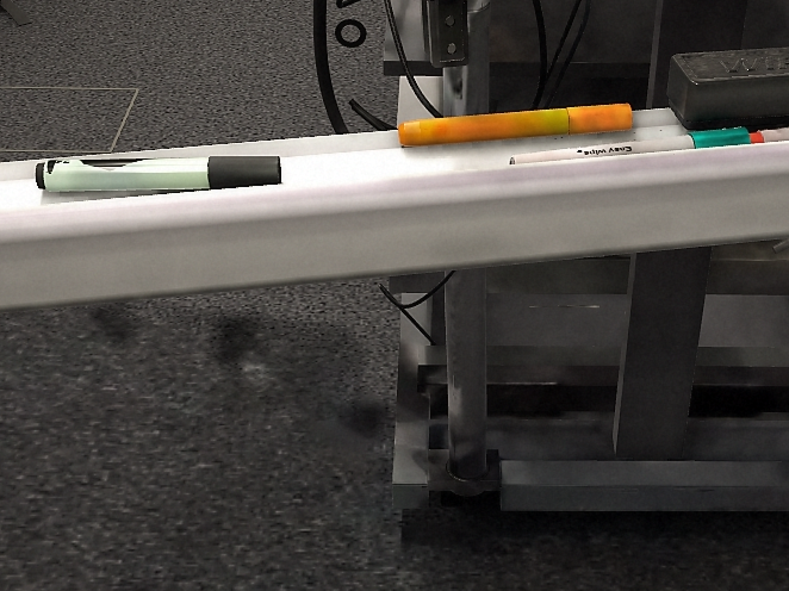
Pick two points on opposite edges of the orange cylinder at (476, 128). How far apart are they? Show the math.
Real size ~ 10.1 cm
Endpoints: (398, 134), (569, 121)
Size in pixels = sqrt((569 - 398)**2 + (134 - 121)**2) = 171 px
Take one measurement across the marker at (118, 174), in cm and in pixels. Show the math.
Real size ~ 9.4 cm
Endpoints: (35, 176), (207, 172)
Size in pixels = sqrt((207 - 35)**2 + (176 - 172)**2) = 172 px
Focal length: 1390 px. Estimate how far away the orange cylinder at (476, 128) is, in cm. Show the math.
Distance from the camera = focal length * real size / size in pixels = 1390 * 10.1 / 171 = 82.1 cm
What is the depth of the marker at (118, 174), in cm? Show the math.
Distance from the camera = focal length * real size / size in pixels = 1390 * 9.4 / 172 = 76.0 cm
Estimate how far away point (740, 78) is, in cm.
80.1
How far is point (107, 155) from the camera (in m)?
0.799
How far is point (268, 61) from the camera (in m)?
2.562
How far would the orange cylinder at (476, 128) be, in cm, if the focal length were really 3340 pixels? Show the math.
Distance from the camera = focal length * real size / size in pixels = 3340 * 10.1 / 171 = 197.3 cm
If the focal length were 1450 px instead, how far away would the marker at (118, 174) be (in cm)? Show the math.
Distance from the camera = focal length * real size / size in pixels = 1450 * 9.4 / 172 = 79.2 cm
